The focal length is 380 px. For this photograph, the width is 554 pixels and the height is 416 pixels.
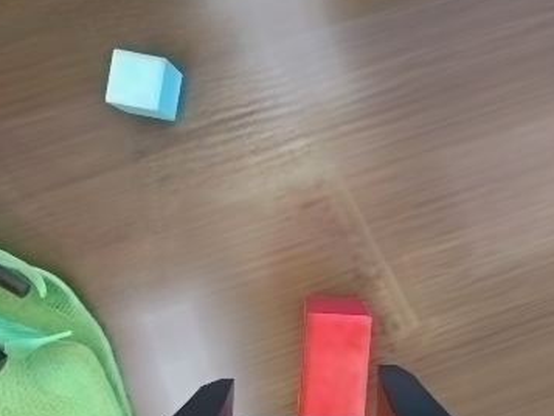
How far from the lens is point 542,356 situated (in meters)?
0.190

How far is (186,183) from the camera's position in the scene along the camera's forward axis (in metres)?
0.200

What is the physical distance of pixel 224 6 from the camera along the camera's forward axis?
195mm

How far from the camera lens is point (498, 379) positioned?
7.57 inches

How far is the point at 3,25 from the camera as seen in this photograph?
7.98 inches

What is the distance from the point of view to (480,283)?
0.191 meters

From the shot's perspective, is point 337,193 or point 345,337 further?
point 337,193

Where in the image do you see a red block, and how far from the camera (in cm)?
(332,390), 17.1 cm

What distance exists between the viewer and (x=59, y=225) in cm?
20.5

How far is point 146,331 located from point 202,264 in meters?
0.043

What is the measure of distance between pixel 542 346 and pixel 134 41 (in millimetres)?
262

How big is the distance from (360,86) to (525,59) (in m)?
0.088

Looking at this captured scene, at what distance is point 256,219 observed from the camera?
0.198 meters

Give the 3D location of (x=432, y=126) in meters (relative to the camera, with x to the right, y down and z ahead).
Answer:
(0.081, -0.042, 0.190)

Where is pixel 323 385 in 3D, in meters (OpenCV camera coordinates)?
(0.022, 0.079, 0.171)

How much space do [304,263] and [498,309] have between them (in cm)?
10.5

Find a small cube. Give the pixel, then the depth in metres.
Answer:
[146,78], 0.175 metres

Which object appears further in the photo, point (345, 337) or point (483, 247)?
point (483, 247)
